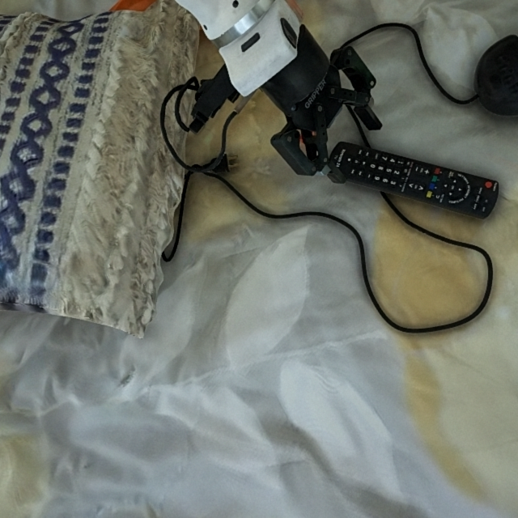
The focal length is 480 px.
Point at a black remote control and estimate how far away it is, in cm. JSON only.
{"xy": [439, 192], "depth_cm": 59.7}
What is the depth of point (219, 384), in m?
0.61
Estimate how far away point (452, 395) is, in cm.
55.4
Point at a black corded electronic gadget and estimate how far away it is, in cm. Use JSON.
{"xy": [506, 83], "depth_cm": 59.2}
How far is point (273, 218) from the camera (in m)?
0.65
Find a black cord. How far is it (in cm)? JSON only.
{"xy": [221, 167], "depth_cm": 67.8}
